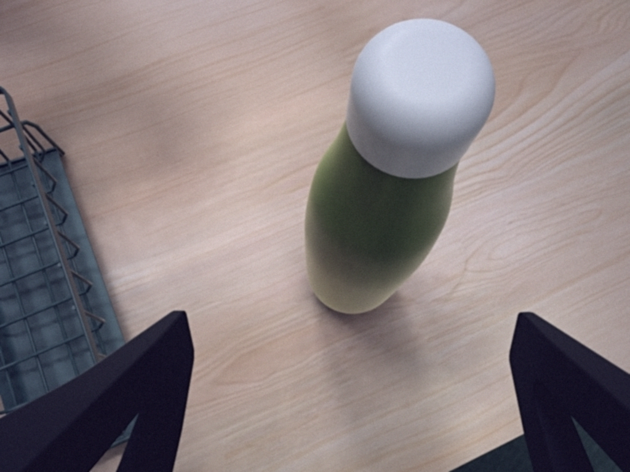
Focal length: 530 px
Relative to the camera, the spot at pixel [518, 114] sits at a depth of 46 cm.
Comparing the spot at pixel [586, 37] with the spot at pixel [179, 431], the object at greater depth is the spot at pixel [586, 37].
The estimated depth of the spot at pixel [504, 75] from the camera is 47 cm.
